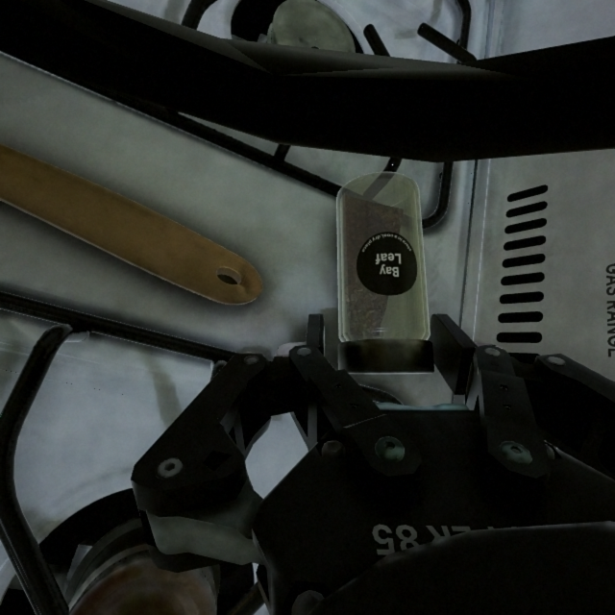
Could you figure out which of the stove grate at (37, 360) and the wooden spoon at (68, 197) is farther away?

The wooden spoon.

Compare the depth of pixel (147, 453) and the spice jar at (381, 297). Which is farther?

The spice jar at (381, 297).

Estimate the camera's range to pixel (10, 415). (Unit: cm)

10.3 cm.

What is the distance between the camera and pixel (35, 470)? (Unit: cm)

14.4 cm.

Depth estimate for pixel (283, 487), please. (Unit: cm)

7.2 cm.

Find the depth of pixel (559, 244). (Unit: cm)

17.4 cm.

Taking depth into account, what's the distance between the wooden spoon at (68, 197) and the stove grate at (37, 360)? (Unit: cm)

6.6 cm.

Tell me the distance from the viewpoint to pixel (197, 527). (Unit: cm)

7.0 cm.

